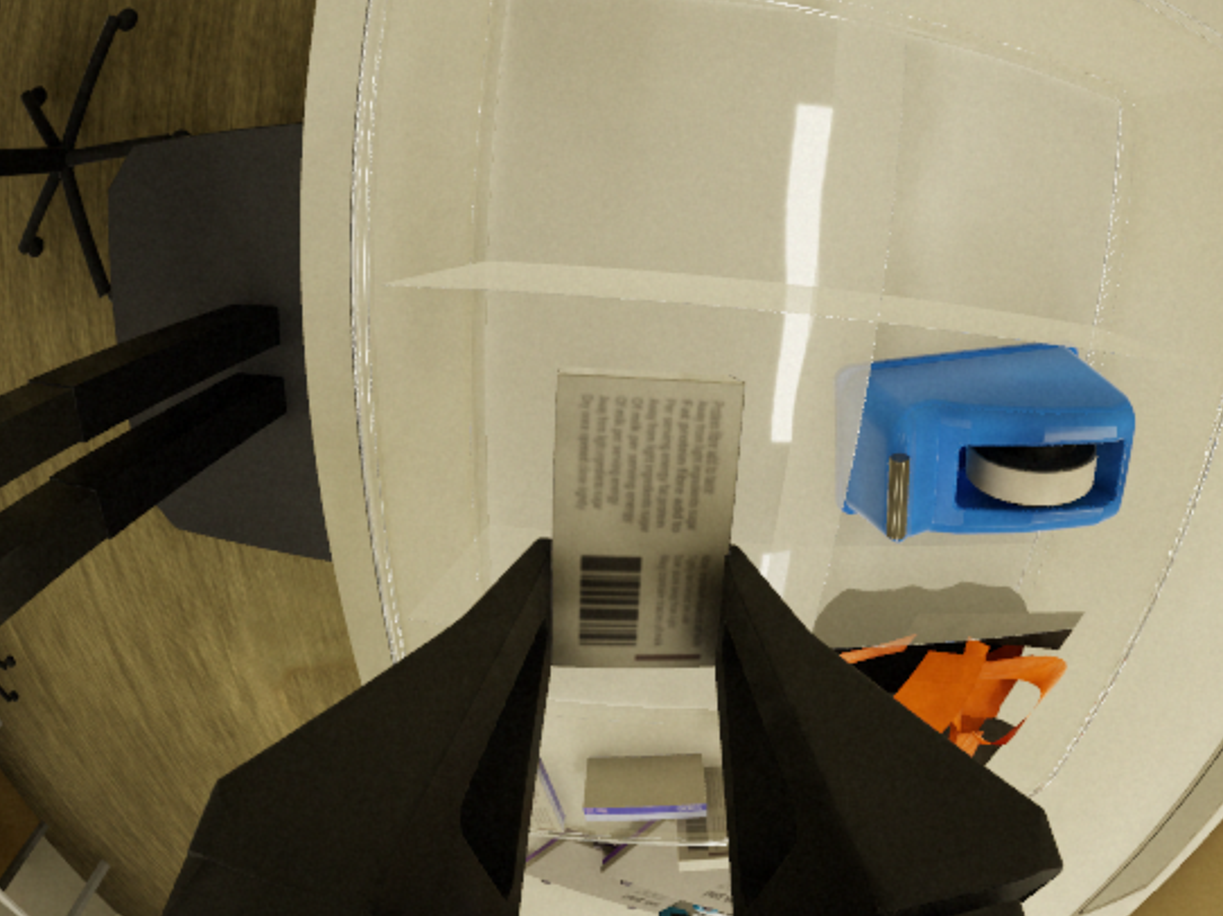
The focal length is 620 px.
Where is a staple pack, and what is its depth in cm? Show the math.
Position in the image: (610, 540)
Opposite edges: (553, 516), (733, 523)
Apparent size = sqrt((733 - 553)^2 + (523 - 516)^2) = 180 px
Actual size: about 3.0 cm
Distance from the camera = focal length * actual size / apparent size = 620 * 3.0 / 180 = 10.3 cm
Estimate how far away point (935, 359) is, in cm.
19.0
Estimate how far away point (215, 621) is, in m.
1.136
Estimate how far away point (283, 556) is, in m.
1.075
